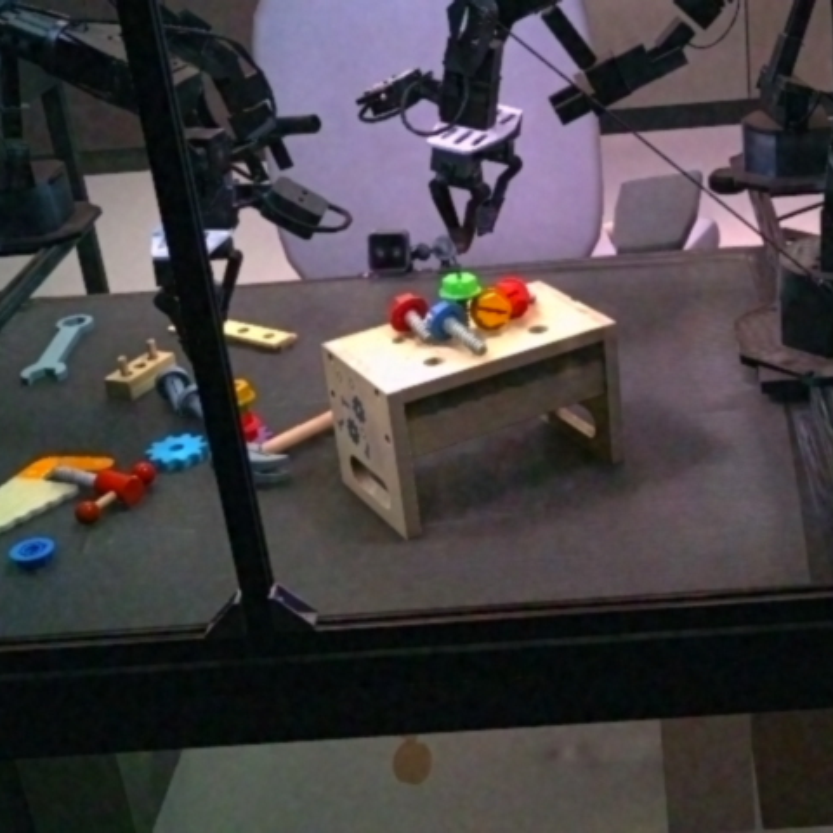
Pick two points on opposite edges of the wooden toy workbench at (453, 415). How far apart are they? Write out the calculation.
True size ≈ 24.1 cm
Endpoints: (338, 449), (619, 368)
Size in the image = √((619 - 338)² + (449 - 368)²) = 292 px
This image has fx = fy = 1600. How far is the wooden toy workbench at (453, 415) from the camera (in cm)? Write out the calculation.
Distance from the camera = focal length × true size / size in the image = 1600 × 24.1 / 292 = 132.1 cm
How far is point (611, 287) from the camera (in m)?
1.706
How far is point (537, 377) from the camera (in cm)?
126.9
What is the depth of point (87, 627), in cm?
117.5
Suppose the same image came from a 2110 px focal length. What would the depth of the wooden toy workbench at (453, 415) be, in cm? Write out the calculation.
Distance from the camera = focal length × true size / size in the image = 2110 × 24.1 / 292 = 174.1 cm
